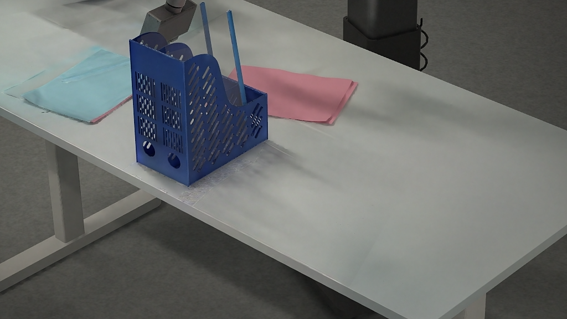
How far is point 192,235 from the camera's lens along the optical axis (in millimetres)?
4818

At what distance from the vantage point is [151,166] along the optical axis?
145.57 inches

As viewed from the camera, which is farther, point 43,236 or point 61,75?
point 43,236

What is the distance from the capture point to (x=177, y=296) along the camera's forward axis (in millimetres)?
4567

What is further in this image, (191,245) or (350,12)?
(191,245)

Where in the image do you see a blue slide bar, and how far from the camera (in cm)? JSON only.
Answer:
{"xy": [231, 29], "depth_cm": 368.4}

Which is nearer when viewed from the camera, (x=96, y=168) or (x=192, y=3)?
(x=192, y=3)

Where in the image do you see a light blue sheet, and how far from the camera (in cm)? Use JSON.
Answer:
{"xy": [103, 87], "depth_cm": 402.1}

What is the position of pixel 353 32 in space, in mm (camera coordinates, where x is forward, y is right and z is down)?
(4302, 183, -331)

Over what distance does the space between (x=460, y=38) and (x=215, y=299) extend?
1.734 m

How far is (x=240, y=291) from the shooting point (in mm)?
4580

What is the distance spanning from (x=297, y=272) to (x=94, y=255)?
1.937 feet

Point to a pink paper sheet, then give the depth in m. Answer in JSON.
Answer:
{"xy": [343, 101], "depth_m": 3.943}

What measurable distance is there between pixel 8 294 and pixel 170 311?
1.523ft

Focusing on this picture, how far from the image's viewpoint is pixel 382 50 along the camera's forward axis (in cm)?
426.0

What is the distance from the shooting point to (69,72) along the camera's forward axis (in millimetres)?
4088

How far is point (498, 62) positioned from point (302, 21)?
0.752 m

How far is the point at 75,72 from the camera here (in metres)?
4.090

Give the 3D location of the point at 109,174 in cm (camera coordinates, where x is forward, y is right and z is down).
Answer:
(511.4, -54.0, 4.5)

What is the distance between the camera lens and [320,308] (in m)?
4.508

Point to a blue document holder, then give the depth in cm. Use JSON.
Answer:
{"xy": [144, 61], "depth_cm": 355.9}
